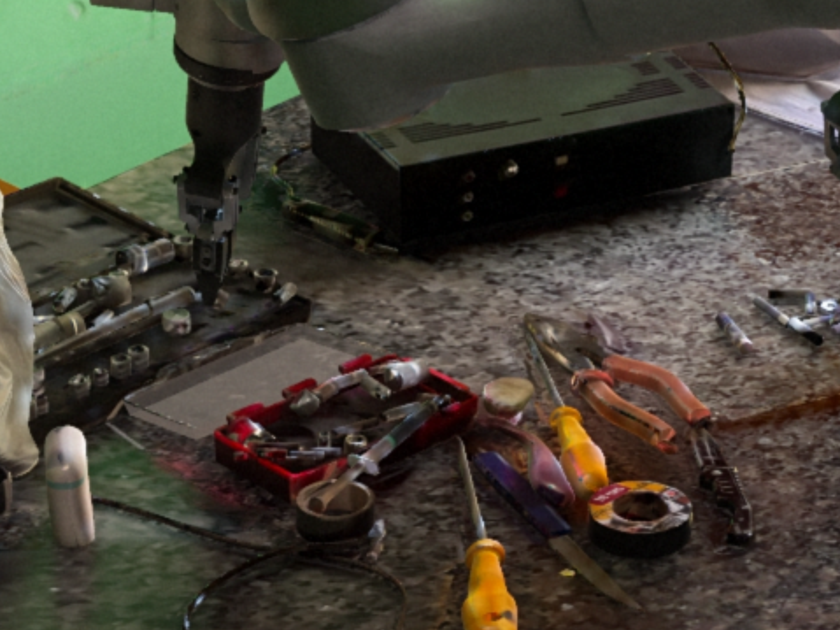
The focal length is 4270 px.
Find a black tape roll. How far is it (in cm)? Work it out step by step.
Pixel: (602, 534)
Edge pixels: (587, 520), (690, 520)
Span in pixels = 690 - 587 = 103 px
Physical span ≈ 6.3 cm
Depth = focal length * physical span / span in pixels = 4270 * 6.3 / 103 = 261.2 cm
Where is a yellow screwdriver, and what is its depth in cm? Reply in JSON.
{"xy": [581, 467], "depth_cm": 267.3}
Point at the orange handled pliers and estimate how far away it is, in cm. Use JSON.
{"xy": [558, 343], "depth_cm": 283.3}
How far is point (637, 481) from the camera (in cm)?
266.6
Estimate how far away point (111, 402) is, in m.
2.739
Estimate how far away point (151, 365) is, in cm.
278.8
